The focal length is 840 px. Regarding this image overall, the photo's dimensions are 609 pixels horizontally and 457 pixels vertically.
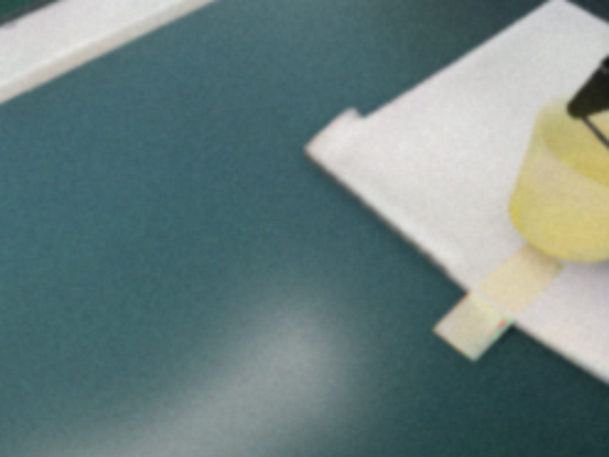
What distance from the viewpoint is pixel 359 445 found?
319mm

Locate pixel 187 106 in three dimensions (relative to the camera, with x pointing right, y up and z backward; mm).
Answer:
(-62, 63, -431)

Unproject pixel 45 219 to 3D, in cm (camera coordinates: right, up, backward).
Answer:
(-11.8, 0.4, -36.6)

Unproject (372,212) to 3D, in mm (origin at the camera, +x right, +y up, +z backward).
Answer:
(28, 7, -399)

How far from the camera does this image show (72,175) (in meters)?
0.387

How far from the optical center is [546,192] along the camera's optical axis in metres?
0.373

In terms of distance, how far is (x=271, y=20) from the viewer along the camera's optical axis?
1.611 ft

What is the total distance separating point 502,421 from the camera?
1.106ft

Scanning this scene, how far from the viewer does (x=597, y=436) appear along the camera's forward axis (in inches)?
13.40

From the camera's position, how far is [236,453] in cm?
30.7

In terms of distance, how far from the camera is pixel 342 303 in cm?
36.2

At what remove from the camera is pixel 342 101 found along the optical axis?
451 mm
